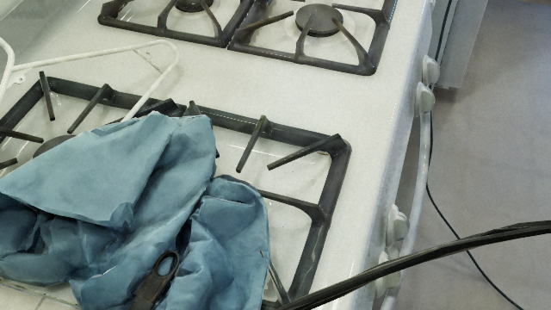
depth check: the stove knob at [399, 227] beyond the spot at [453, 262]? No.
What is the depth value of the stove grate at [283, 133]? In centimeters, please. 71.5
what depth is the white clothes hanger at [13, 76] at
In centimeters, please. 63.4
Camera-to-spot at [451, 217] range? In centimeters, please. 176.1
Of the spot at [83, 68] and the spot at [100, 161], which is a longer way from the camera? spot at [83, 68]
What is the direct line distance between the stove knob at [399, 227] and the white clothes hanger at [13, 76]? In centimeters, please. 49.9
